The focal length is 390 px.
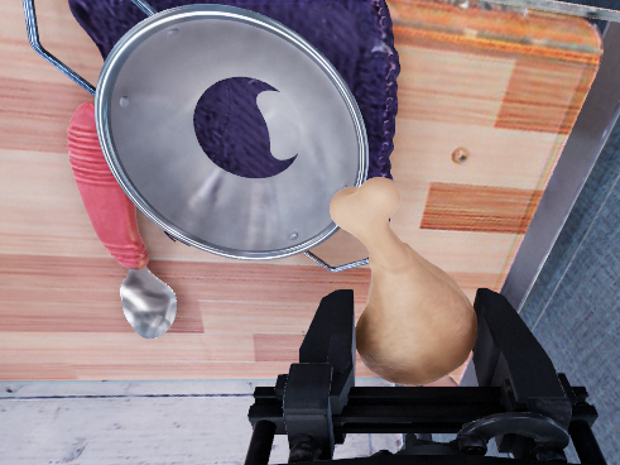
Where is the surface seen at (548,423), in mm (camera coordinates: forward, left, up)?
(85, -60, -48)

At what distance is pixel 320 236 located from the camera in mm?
174

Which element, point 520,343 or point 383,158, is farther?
point 383,158

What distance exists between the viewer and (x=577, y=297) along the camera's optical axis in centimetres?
24.6

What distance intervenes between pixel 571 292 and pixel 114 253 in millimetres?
290

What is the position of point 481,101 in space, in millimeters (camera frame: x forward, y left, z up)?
(178, -82, 61)

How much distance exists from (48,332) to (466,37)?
0.288 meters

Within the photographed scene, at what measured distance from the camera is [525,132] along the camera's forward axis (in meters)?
0.184

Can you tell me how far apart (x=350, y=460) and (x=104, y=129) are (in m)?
0.135

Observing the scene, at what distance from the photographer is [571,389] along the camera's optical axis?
3.91 inches

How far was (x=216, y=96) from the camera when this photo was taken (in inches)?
6.89

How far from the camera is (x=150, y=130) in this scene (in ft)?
0.569

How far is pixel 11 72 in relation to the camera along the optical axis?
0.187 m

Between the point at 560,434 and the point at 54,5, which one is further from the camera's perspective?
the point at 54,5

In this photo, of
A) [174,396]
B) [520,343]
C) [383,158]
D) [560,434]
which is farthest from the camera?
[174,396]

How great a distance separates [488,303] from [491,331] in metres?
0.013

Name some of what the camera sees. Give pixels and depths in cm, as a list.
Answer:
- chicken [393,341]: 12.2 cm
- silver metal container [137,128]: 16.8 cm
- spoon [154,300]: 24.9 cm

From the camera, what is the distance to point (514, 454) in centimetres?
10.1
